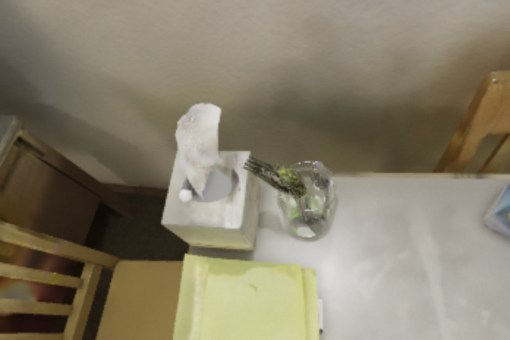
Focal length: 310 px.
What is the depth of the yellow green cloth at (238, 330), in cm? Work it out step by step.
Physical size ≈ 20.2 cm
Endpoints: (174, 325), (319, 338)
Size in the image = sqrt((319 - 174)^2 + (338 - 325)^2) = 146 px
Depth = focal length * physical size / size in the image = 310 * 20.2 / 146 = 42.9 cm
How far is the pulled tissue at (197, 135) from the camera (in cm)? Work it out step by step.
Physical size ≈ 11.4 cm
Endpoints: (196, 191), (199, 104)
Size in the image = sqrt((199 - 196)^2 + (191 - 104)^2) = 87 px
Depth = focal length * physical size / size in the image = 310 * 11.4 / 87 = 40.6 cm
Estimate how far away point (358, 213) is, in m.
0.498
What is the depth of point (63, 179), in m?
1.022
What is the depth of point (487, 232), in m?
0.451
